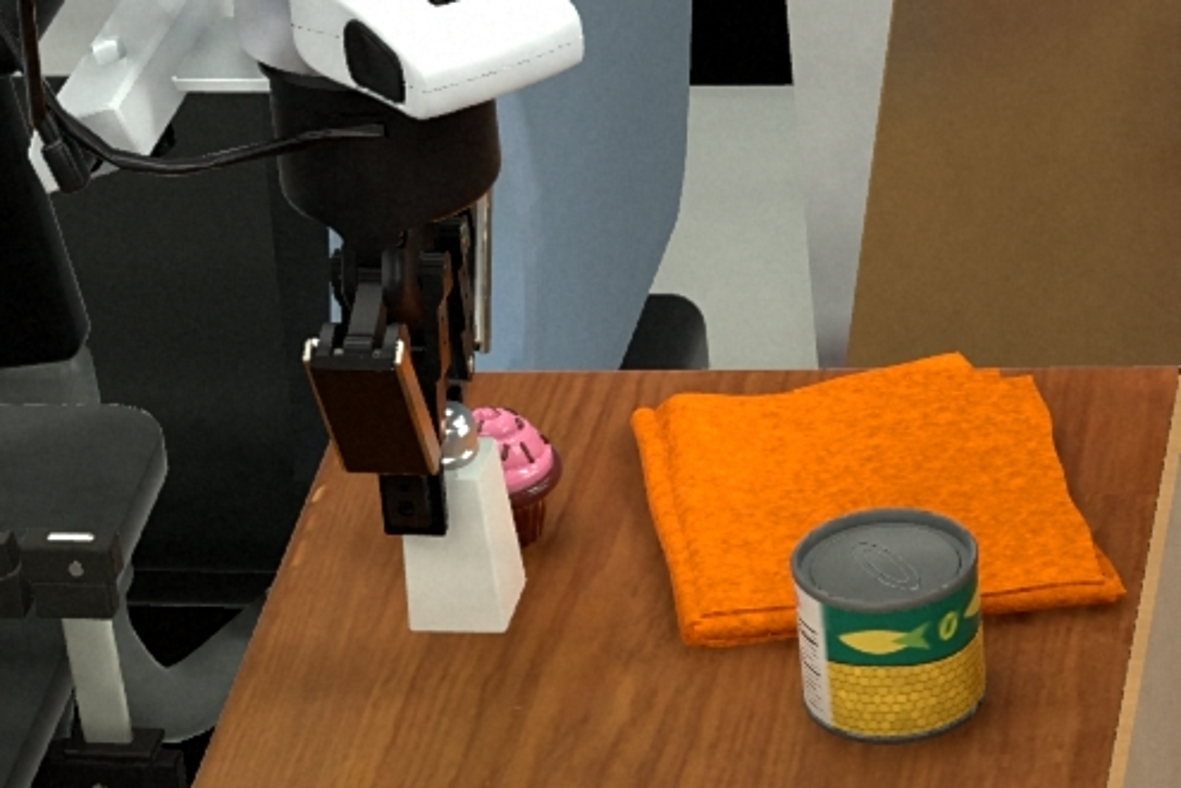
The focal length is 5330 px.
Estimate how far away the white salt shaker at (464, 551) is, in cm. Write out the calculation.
True size ≈ 8.2 cm
Opposite edges: (464, 405), (464, 632)
Apparent size = 632 - 405 = 227 px
Depth = focal length · true size / apparent size = 5330 · 8.2 / 227 = 192.5 cm
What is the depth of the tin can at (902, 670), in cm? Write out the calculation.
True size ≈ 6.3 cm
Opposite edges: (802, 680), (985, 663)
Apparent size = √((985 - 802)² + (680 - 663)²) = 184 px
Depth = focal length · true size / apparent size = 5330 · 6.3 / 184 = 182.5 cm
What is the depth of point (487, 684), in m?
1.885
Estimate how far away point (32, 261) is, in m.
2.511
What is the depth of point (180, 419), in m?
2.679
